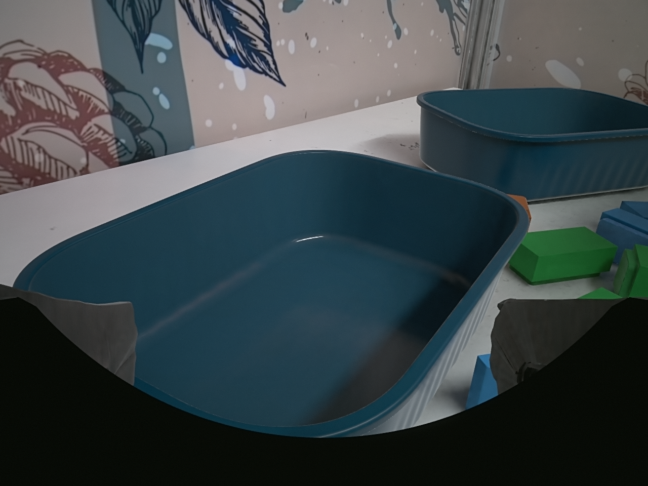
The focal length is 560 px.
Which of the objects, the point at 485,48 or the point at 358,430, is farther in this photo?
the point at 485,48

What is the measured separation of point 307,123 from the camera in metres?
0.677

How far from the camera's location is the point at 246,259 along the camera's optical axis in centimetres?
35.1

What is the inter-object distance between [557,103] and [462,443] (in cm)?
68.9

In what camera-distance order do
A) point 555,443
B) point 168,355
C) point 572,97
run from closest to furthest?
point 555,443, point 168,355, point 572,97

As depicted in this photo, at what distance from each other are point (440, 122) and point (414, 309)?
23.8 centimetres

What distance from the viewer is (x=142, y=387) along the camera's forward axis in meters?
0.166

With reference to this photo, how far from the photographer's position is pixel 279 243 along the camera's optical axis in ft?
1.239

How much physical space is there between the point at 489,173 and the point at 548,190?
0.186ft

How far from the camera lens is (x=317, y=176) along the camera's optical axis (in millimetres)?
380

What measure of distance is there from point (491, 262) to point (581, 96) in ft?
1.540

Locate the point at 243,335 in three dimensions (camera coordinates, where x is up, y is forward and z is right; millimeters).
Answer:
(-49, 295, -42)

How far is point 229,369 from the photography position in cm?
27.1

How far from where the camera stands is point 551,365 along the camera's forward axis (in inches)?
0.65

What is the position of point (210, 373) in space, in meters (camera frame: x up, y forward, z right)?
(-0.062, 0.268, -0.054)

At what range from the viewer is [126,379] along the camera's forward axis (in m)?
0.090

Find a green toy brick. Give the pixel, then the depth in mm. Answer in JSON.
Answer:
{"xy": [538, 247], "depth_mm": 363}

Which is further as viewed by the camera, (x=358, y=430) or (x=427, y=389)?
(x=427, y=389)
